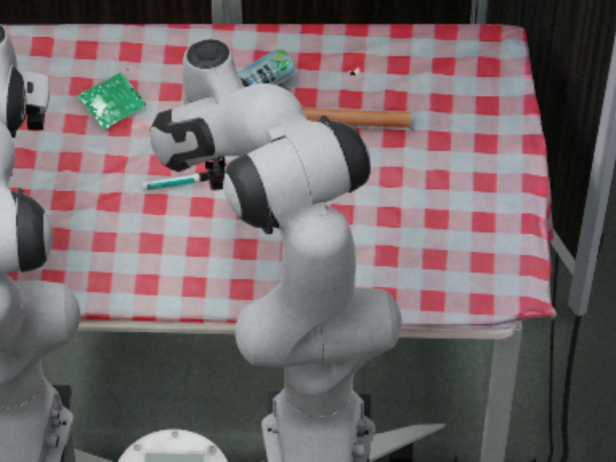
How far is the white marker at pixel (x=170, y=182) from where the picture was taken in centimetres?
462 cm.
how far apart the green flat packet at pixel (x=114, y=108) and pixel (x=279, y=435)
Give it in centimetres.
74 cm.
Work out how far pixel (x=517, y=210) is from the white marker at pixel (x=170, y=182). Give it in centimetres.
61 cm.
